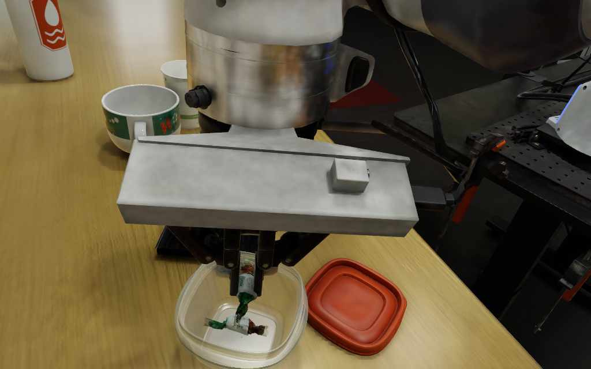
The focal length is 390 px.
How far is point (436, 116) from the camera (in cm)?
27.9
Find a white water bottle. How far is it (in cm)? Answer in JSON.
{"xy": [43, 40], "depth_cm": 79.0}
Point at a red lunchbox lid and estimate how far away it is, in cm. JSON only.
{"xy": [358, 296], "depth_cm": 46.8}
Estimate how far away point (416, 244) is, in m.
0.56
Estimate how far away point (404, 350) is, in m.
0.42
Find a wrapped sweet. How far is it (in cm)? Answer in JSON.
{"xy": [246, 292], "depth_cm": 33.5}
